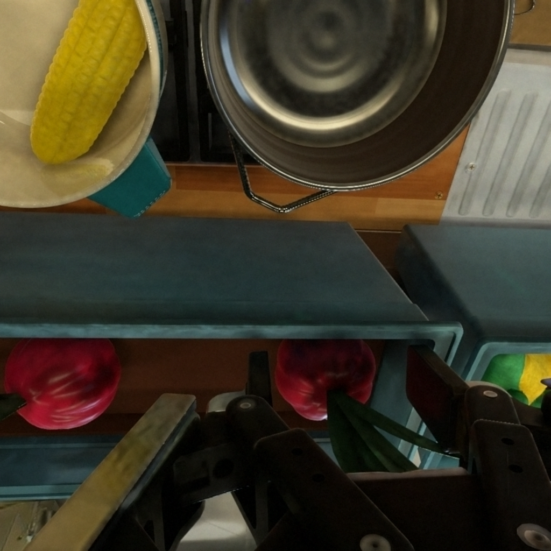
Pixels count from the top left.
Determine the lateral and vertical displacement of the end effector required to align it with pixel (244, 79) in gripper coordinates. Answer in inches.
Left 1.4 in, then up 4.6 in
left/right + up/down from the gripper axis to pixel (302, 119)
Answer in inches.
Left 0.1 in, then up 3.9 in
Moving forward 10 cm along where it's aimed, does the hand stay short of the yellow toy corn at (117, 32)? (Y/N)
N
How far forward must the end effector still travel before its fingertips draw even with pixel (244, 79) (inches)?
3.6 in
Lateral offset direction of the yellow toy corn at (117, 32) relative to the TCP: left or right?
Left
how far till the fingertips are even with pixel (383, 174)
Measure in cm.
5.3 cm
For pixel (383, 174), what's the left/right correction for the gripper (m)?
Right 0.029 m
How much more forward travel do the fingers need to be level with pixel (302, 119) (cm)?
10.0 cm
